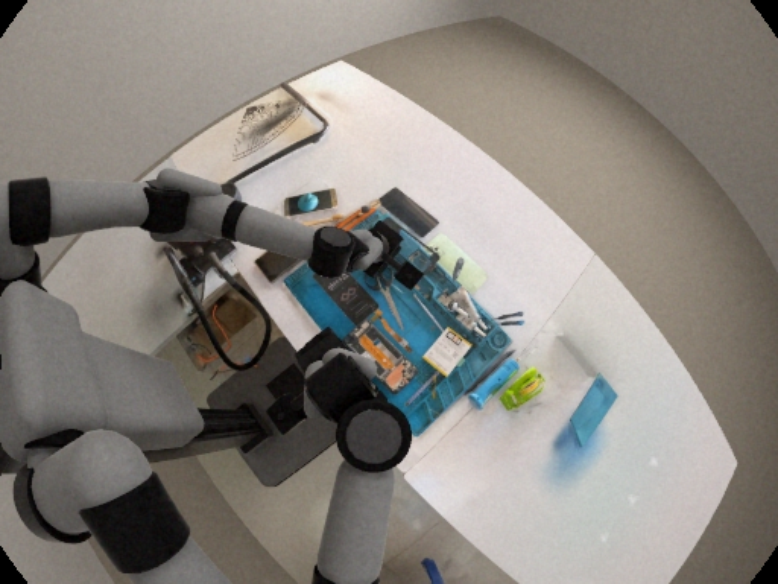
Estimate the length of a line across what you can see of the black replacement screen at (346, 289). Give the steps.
Real span ~ 6.9 cm
Endpoints: (334, 301), (356, 281)
Apparent span = sqrt((356 - 334)**2 + (301 - 281)**2) = 30 px
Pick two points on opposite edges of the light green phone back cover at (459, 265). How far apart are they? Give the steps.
Real span ~ 16.3 cm
Endpoints: (431, 239), (481, 285)
Apparent span = sqrt((481 - 431)**2 + (285 - 239)**2) = 68 px
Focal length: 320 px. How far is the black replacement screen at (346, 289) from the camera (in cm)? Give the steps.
Distance = focal length * real span / apparent span = 320 * 6.9 / 30 = 73.6 cm
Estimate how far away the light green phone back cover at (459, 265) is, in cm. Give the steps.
Distance = focal length * real span / apparent span = 320 * 16.3 / 68 = 76.7 cm
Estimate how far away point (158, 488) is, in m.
0.175
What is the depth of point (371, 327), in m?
0.685
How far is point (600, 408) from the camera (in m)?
0.614
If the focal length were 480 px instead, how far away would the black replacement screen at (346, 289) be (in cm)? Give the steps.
Distance = focal length * real span / apparent span = 480 * 6.9 / 30 = 110.4 cm
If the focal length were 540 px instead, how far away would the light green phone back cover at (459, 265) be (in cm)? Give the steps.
Distance = focal length * real span / apparent span = 540 * 16.3 / 68 = 129.4 cm
